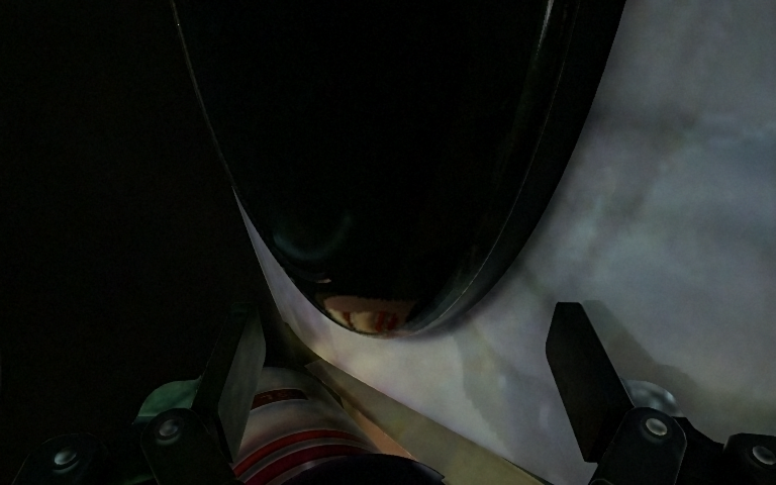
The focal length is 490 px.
### In image terms, is point x=353, y=460 left of the end effector?
yes

### Point x=316, y=442 sideways from the fingers: how far in centimetres? Round it.
8 centimeters to the left

### how much do we shift the wrist sideways to center the fingers on point x=180, y=5
Answer in centimetres. Round it.
19 centimeters to the left

### Along the line the hand is pointing, how far ahead of the fingertips does point x=316, y=442 lie in centimetres? Round it.
17 centimeters

